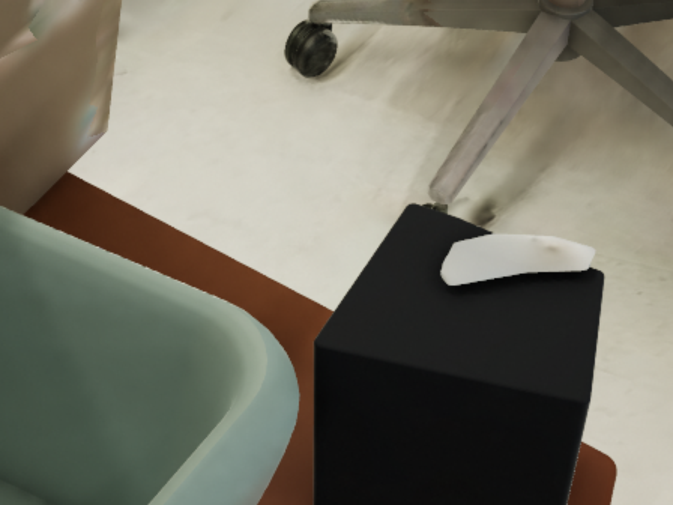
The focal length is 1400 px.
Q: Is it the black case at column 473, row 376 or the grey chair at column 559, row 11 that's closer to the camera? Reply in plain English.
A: Closer: the black case
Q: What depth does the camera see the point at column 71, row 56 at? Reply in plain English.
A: Approximately 845 mm.
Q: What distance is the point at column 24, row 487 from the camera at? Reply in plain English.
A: Maybe 744 mm.
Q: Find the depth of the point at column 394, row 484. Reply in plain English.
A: 709 mm from the camera.
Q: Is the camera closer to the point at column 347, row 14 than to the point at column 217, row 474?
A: no
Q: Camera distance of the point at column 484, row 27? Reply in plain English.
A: I'd estimate 1860 mm.
